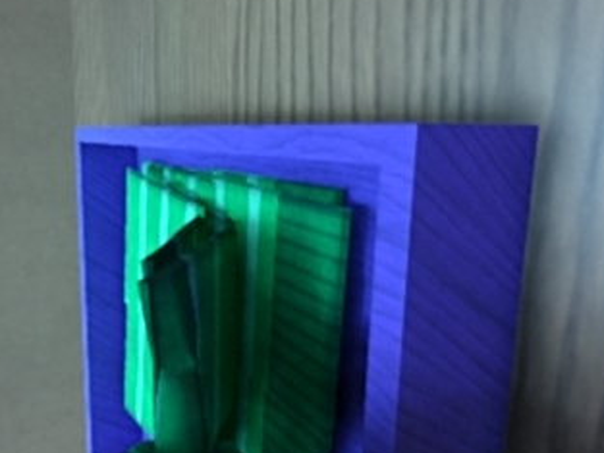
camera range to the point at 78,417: 44.3 cm
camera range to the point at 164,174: 24.5 cm
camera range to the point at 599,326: 12.0 cm
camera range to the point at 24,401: 40.9 cm
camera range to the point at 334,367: 16.3 cm
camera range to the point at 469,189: 11.2 cm
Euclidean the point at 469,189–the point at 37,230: 38.4 cm
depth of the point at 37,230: 39.8 cm
